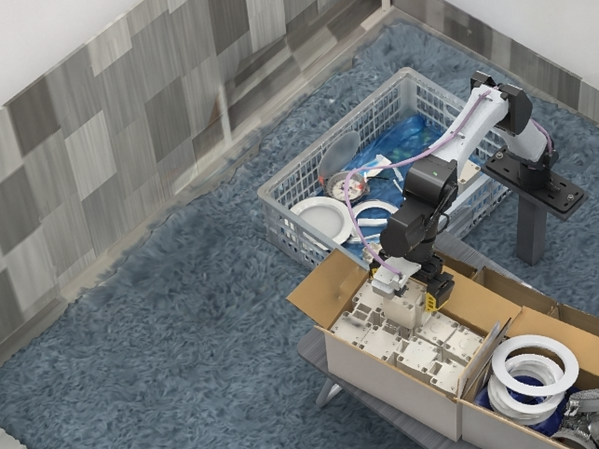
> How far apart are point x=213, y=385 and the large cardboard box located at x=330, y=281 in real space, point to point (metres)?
0.48 m.
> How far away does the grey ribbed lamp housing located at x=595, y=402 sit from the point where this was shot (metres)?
2.81 m.
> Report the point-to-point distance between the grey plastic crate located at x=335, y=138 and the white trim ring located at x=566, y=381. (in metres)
0.97 m.
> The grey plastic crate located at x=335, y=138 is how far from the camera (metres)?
3.62 m.
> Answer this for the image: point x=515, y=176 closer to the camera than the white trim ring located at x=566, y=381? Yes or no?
No.
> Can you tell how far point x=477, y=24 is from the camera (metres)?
3.86 m.
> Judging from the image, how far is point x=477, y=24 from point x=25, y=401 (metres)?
1.35 m.
